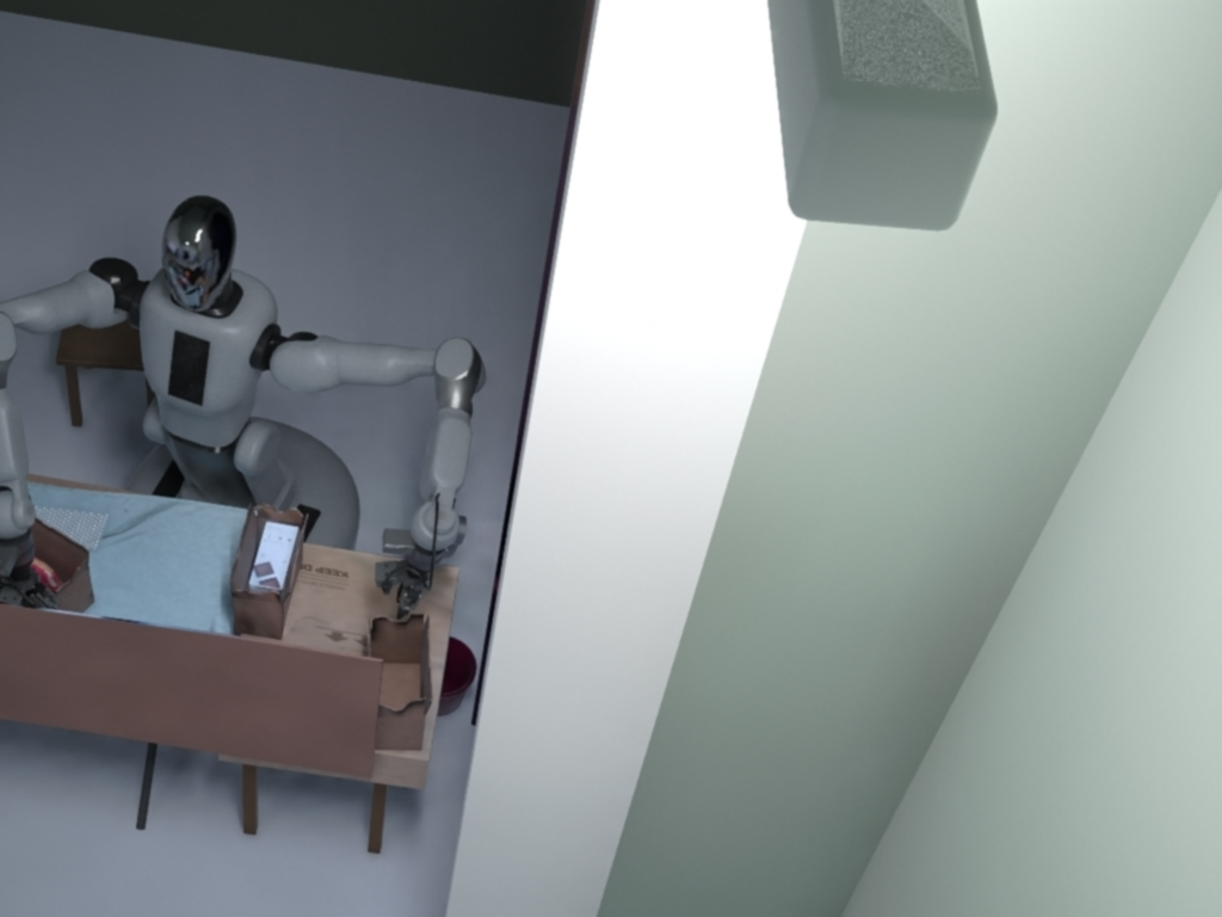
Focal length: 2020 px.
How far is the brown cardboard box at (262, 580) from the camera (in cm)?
430.8
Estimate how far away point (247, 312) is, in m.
4.132
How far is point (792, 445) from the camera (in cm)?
267.0
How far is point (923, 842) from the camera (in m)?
3.168
